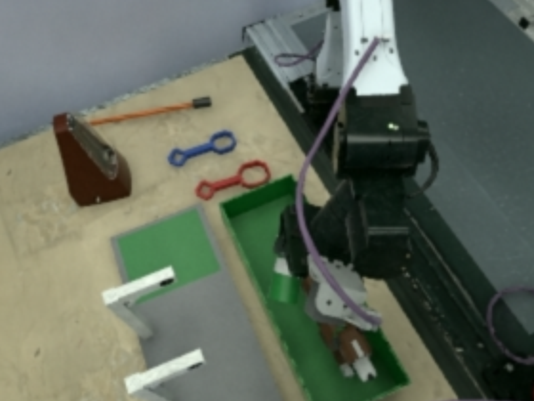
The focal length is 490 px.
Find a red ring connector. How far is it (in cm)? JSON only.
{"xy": [258, 163], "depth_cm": 91.5}
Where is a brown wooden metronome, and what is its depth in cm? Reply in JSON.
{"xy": [90, 193], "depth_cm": 88.6}
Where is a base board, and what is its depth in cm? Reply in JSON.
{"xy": [203, 386], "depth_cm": 73.4}
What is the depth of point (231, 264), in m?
0.83
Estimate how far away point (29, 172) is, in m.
0.97
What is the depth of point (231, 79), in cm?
103.7
